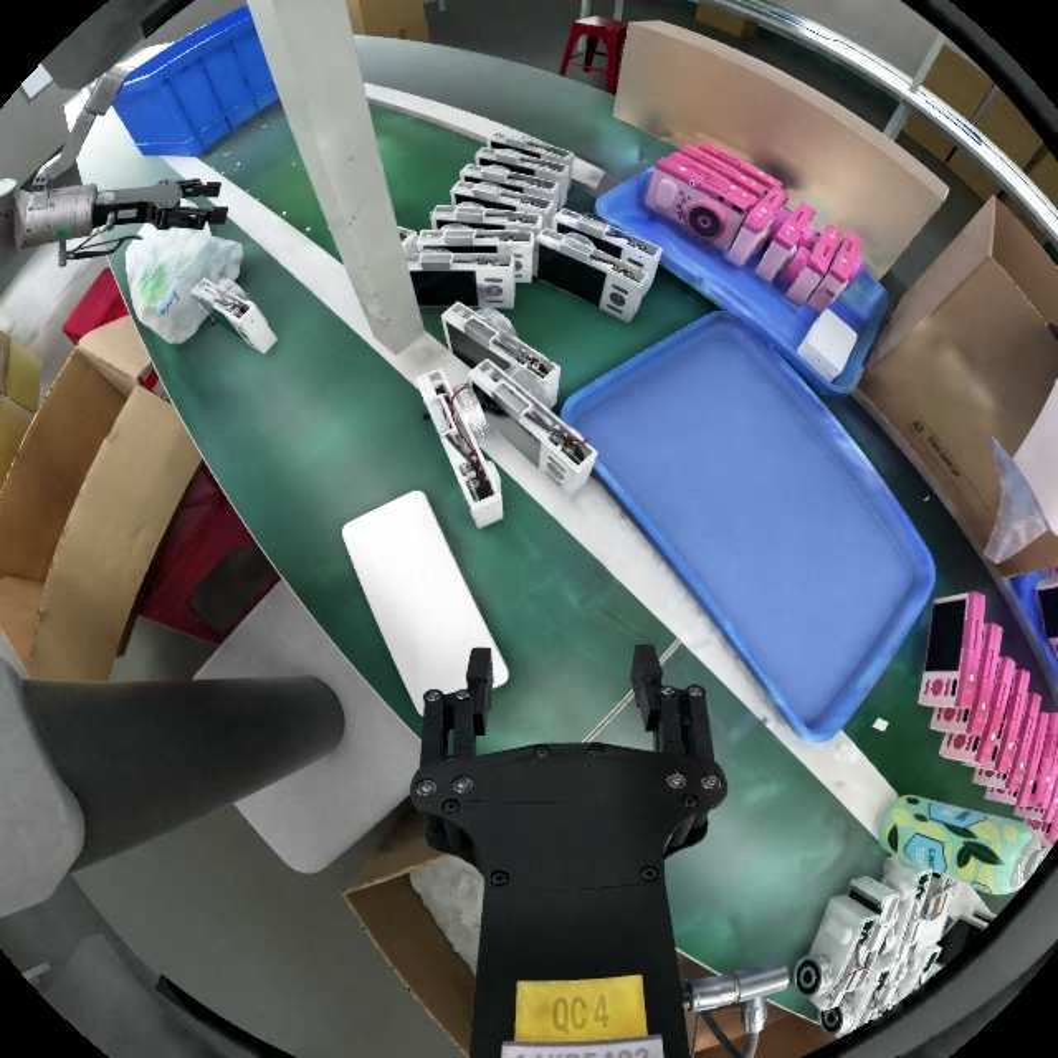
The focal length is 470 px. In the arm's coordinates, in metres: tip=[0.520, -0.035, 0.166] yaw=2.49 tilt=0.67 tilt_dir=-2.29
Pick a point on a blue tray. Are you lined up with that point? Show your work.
Blue tray: at (719, 485)
Spot straight below the gripper: (540, 658)
Error right in the picture ≈ 0.160 m
Error up in the picture ≈ 0.143 m
Picture right, in the arm's axes = (cos(yaw), sin(yaw)) = (cos(2.49), sin(2.49)) = (-0.795, 0.606)
Picture up, in the arm's axes = (-sin(yaw), cos(yaw)) = (-0.606, -0.795)
Move = error right × picture right + error up × picture up = 0.160 × (-0.795, 0.606) + 0.143 × (-0.606, -0.795) = (-0.214, -0.017) m
Goal = tip + move = (0.520, -0.035) + (-0.214, -0.017) = (0.306, -0.052) m
Distance to move = √((-0.214)² + (-0.017)²) = 0.215 m
Lined up (within 0.02 m)? 0.215 ≥ 0.02, so no
